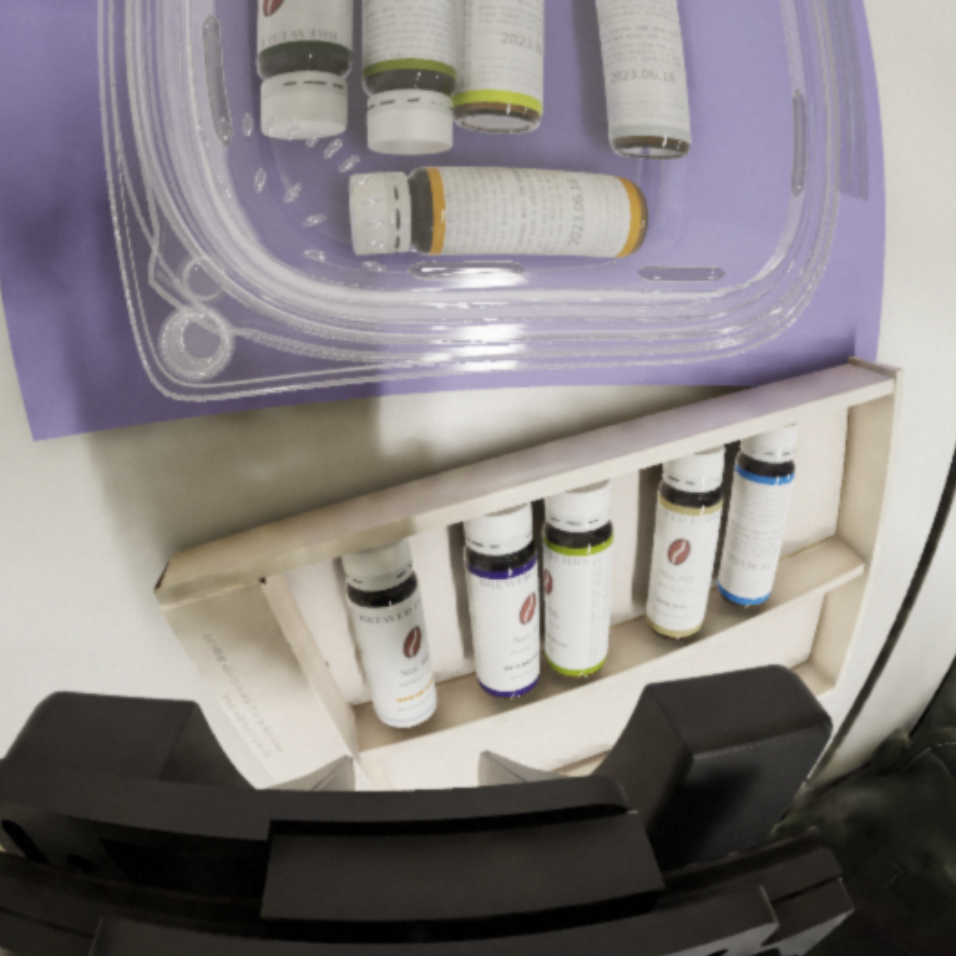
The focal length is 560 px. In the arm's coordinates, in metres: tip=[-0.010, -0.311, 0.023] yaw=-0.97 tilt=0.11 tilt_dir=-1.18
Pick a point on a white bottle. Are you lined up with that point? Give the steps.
White bottle: at (393, 652)
Going straight down, the gripper lands at: (401, 686)
Gap right in the picture ≈ -0.002 m
Gap up in the picture ≈ 0.015 m
Picture right, in the arm's axes = (cos(yaw), sin(yaw)) = (cos(-0.97), sin(-0.97)) = (0.565, -0.825)
Picture up, in the arm's axes = (-sin(yaw), cos(yaw)) = (0.825, 0.565)
Move = gap right × picture right + gap up × picture up = -0.002 × (0.565, -0.825) + 0.015 × (0.825, 0.565) = (0.011, 0.010) m
New position = tip + move = (-0.010, -0.311) + (0.011, 0.010) = (0.001, -0.301) m
Length of the move = √(0.011² + 0.010²) = 0.015 m
Lined up (within 0.02 m)? 0.015 < 0.02, so yes
